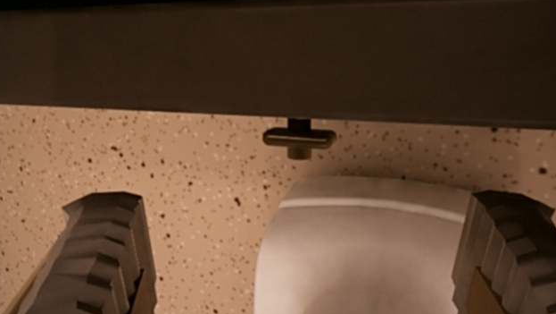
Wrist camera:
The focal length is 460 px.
<question>Compute the depth of the spot at 222,147 in camera coordinates. Use millimetres. Return JSON.</question>
<answer>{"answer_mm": 951}</answer>
<question>How far does the spot at 161,216 lie from the point of view of this shot, in millimetres? Return JSON.</question>
<answer>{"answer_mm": 1043}</answer>
<question>How much farther from the viewer is the spot at 469,235 than the spot at 322,43, in millimetres? Return JSON.</question>
<answer>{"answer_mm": 31}</answer>
